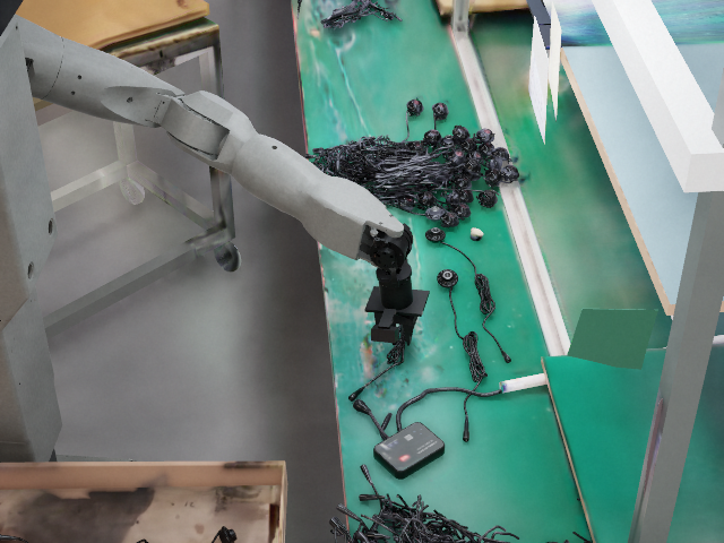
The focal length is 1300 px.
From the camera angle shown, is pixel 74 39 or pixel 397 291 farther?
pixel 74 39

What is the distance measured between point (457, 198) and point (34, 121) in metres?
0.92

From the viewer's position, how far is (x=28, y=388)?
231.8 centimetres

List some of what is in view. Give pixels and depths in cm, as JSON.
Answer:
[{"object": "black cords", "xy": [347, 10], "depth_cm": 328.2}, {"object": "black control box", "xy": [403, 455], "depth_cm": 211.6}, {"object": "thick black cable", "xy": [417, 397], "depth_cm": 223.3}]

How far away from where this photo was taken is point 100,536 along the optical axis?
2.17 meters

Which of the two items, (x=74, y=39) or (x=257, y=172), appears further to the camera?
(x=74, y=39)

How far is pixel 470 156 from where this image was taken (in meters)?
2.77

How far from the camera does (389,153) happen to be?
2743 mm

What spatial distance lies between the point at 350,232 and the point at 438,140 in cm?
70.4

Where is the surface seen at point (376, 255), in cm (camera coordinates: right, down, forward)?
(2.4, -2.8, 219.7)

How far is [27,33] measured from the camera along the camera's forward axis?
7.140ft

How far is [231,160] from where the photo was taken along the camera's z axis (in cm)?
229.0

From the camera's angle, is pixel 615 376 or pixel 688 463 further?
pixel 615 376

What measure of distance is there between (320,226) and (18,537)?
0.72 m

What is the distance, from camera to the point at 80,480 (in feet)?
7.35

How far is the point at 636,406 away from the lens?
2.18 m

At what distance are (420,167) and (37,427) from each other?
0.92 meters

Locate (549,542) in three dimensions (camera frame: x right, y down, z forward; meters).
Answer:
(0.284, 0.412, 1.973)
